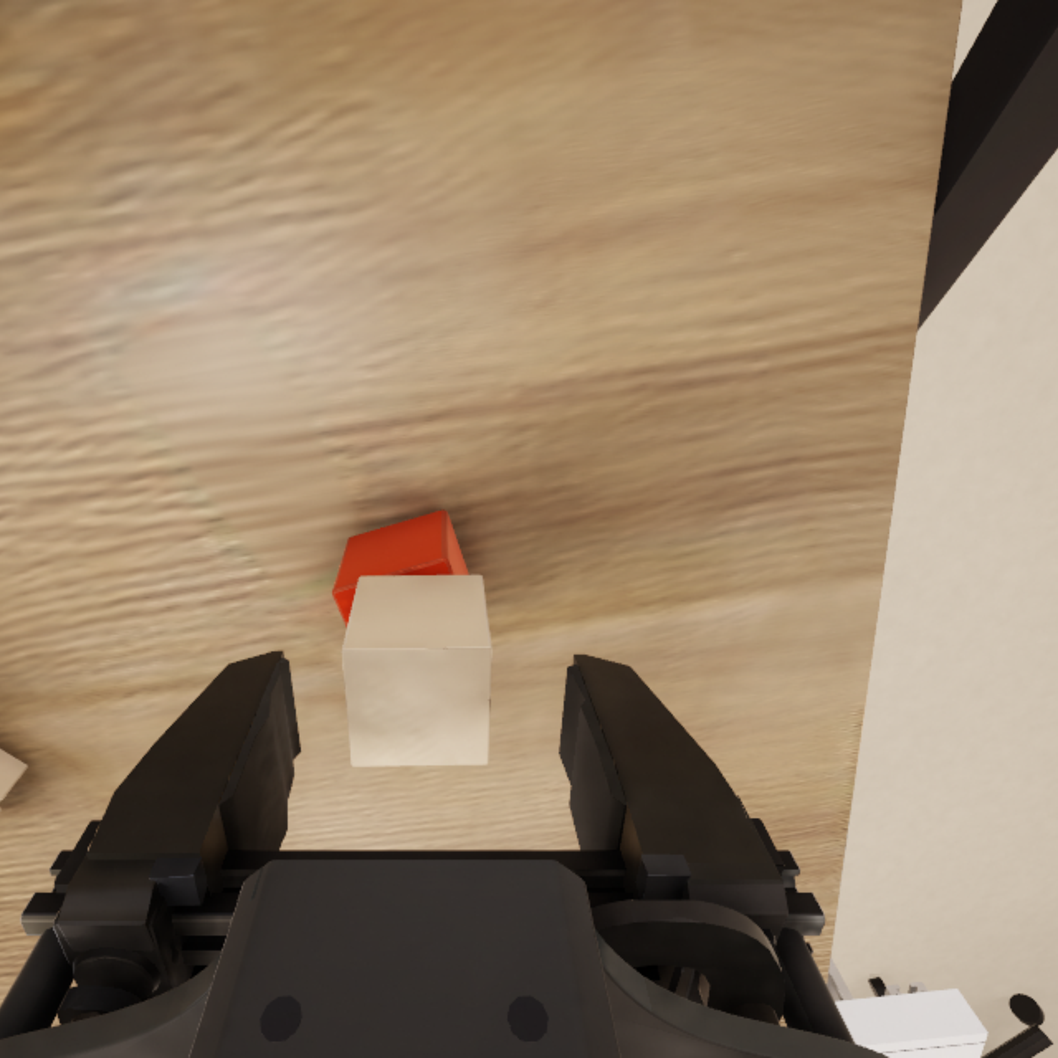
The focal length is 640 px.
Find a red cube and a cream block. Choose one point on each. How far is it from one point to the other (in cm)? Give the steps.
Red cube: pixel (382, 552), depth ≈ 16.2 cm
Cream block: pixel (428, 681), depth ≈ 12.5 cm
Offset across the image ≈ 2.7 cm
Depth offset = 16.2 - 12.5 = 3.7 cm
Distance = √(offset across the image² + depth offset²) = √(2.7² + 3.7²) = 4.6 cm
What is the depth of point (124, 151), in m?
0.140
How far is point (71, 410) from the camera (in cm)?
16.3
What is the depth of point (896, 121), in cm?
14.0
